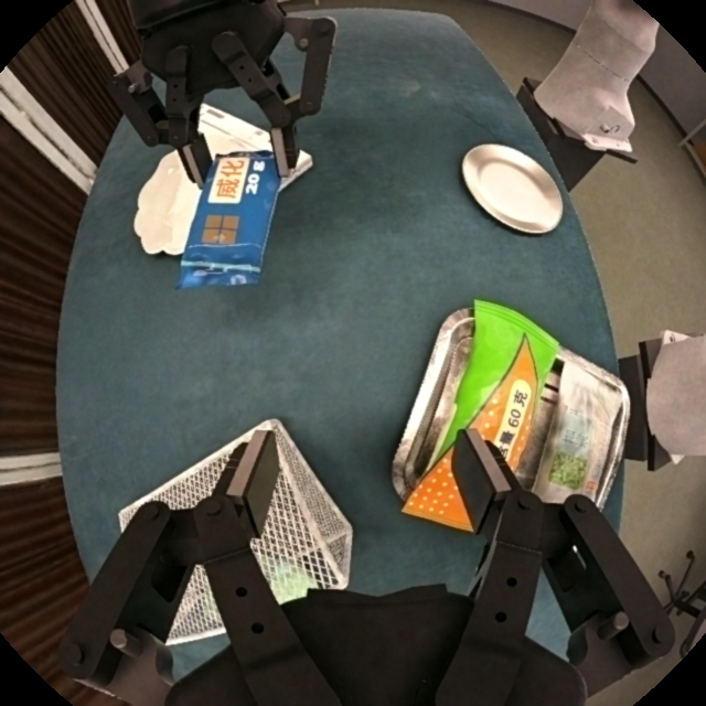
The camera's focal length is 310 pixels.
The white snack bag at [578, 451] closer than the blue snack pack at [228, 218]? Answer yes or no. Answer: no
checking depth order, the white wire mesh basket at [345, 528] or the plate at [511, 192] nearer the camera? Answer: white wire mesh basket
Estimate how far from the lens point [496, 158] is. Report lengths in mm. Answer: 310
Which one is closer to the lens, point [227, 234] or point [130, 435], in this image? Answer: point [227, 234]
